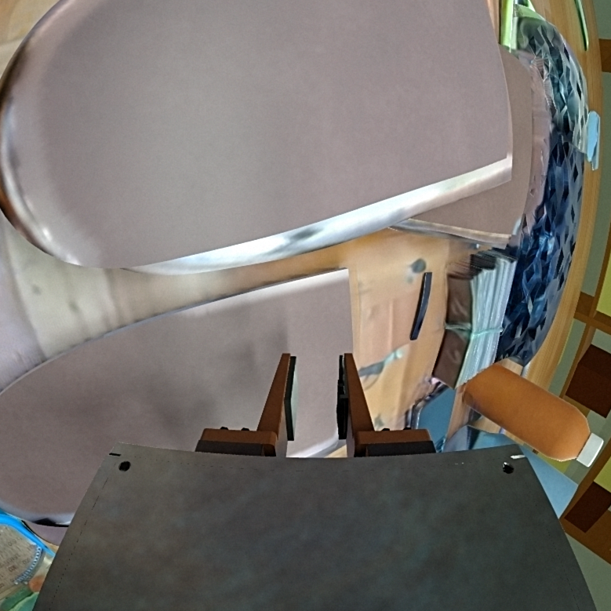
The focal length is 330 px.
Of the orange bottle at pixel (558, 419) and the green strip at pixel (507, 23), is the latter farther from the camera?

No.

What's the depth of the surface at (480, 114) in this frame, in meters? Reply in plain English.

The surface at (480, 114) sits 0.171 m from the camera.

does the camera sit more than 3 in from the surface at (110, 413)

Yes.

